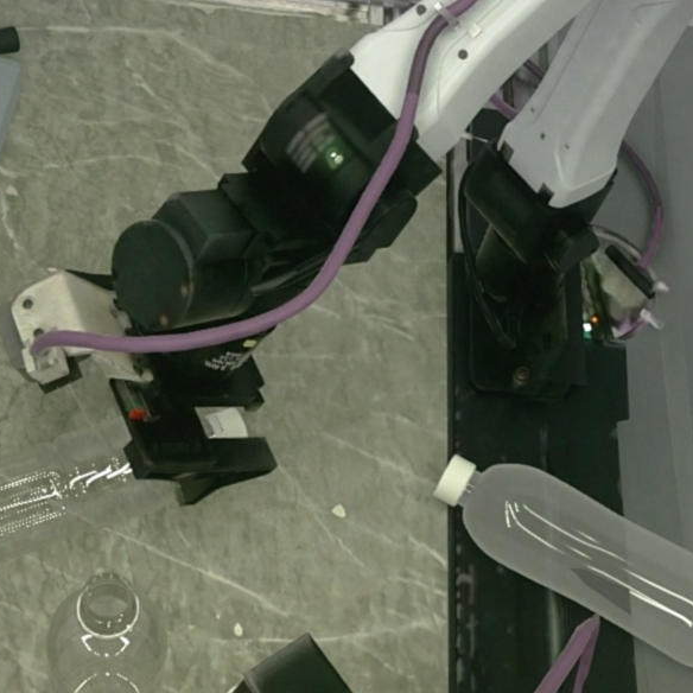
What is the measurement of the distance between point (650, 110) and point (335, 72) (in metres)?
0.52

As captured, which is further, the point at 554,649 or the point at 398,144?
the point at 554,649

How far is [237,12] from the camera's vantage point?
125.9 cm

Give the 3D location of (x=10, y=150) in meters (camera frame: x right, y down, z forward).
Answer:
(-0.245, -0.143, 1.160)

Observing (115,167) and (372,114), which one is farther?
(115,167)

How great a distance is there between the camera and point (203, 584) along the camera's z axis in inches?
39.71

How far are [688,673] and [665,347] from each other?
24.6 centimetres

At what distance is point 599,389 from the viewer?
3.681ft

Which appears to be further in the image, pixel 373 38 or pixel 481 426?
pixel 481 426

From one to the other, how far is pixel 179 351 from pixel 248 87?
1.291 ft

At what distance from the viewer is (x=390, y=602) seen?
1021 mm

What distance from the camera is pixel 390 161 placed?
76.7cm

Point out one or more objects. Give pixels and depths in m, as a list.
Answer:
- clear bottle (109, 667): 0.808 m
- plain bottle (523, 540): 0.996 m

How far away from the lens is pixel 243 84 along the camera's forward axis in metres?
1.22

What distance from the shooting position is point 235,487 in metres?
1.05

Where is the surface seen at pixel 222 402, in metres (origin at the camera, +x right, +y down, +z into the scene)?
(-0.071, 0.032, 0.910)

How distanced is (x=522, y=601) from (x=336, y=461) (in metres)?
0.15

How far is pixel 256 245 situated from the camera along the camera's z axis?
2.647 feet
